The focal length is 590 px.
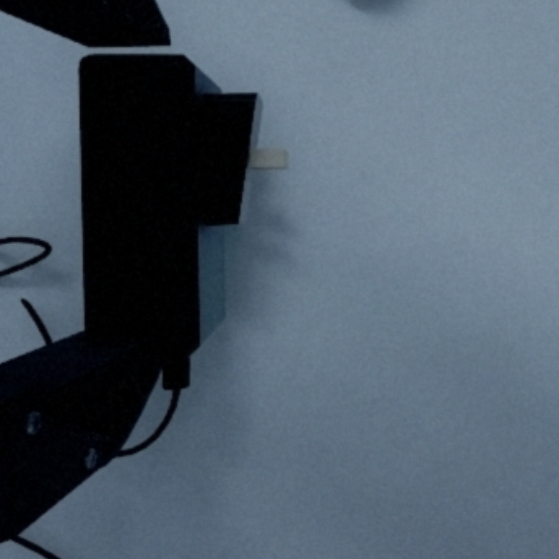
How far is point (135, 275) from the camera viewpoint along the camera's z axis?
17.5cm

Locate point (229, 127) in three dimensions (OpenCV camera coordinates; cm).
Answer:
(-1.5, -4.6, 17.6)

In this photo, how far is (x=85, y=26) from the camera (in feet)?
0.521

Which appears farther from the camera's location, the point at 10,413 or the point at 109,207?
the point at 109,207

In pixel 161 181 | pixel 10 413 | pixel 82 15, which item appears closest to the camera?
pixel 10 413

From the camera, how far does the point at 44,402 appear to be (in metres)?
0.132

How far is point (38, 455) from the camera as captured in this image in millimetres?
131

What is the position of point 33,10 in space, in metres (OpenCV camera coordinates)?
(-0.059, -0.066, 0.146)

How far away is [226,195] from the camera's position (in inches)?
7.04

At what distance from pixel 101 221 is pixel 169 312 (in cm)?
3.2

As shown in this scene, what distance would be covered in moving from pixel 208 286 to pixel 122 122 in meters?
0.055

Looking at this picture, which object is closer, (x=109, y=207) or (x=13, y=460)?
(x=13, y=460)

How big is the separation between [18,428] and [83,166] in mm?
76

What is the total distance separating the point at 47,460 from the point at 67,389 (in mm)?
14

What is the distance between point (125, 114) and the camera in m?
0.168

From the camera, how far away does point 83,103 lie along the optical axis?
169mm

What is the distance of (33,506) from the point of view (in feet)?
0.430

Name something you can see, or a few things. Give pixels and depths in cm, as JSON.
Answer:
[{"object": "black power adapter", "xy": [153, 226], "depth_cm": 17.2}]
